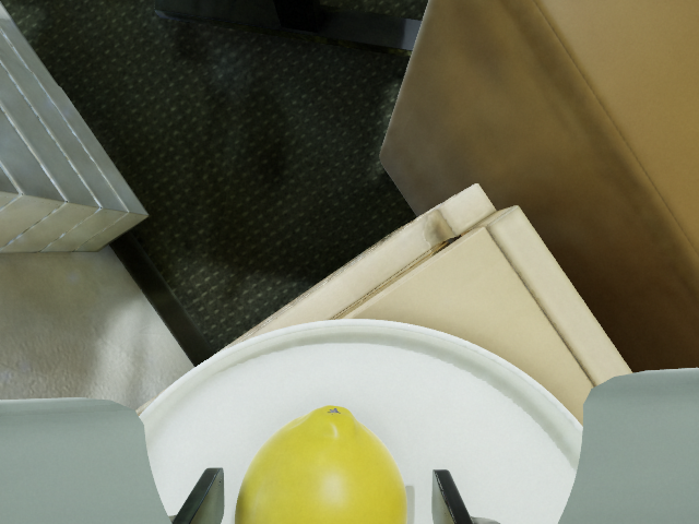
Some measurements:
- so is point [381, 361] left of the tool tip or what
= No.
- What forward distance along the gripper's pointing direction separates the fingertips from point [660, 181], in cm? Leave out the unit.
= 5.7
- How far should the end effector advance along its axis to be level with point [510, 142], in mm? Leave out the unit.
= 156
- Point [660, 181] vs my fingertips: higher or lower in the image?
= Higher.
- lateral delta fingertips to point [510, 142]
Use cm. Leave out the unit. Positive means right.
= +14.4
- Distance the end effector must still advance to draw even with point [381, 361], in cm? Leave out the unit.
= 1.6
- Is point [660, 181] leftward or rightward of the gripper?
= right
